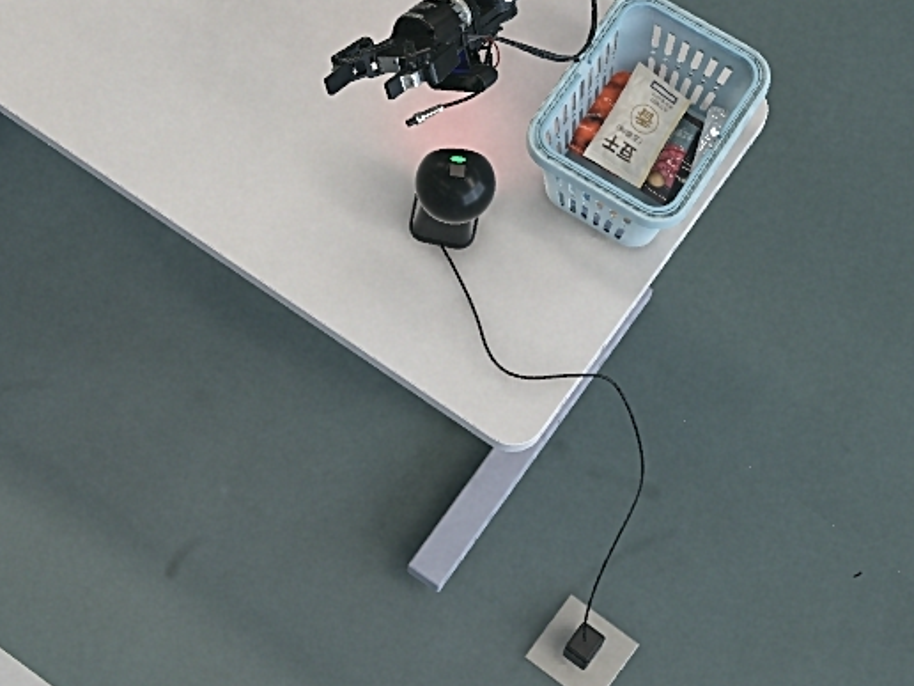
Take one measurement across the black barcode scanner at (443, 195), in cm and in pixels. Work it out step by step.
Real size ≈ 9.3 cm
Endpoints: (414, 189), (489, 205)
Apparent size = sqrt((489 - 414)^2 + (205 - 189)^2) = 77 px
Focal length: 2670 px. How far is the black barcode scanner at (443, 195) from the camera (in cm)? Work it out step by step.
Distance from the camera = focal length * real size / apparent size = 2670 * 9.3 / 77 = 322.5 cm
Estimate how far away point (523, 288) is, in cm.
331.0
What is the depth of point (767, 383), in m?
4.044
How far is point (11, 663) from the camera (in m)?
3.085
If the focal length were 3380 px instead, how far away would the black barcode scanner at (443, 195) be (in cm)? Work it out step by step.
Distance from the camera = focal length * real size / apparent size = 3380 * 9.3 / 77 = 408.2 cm
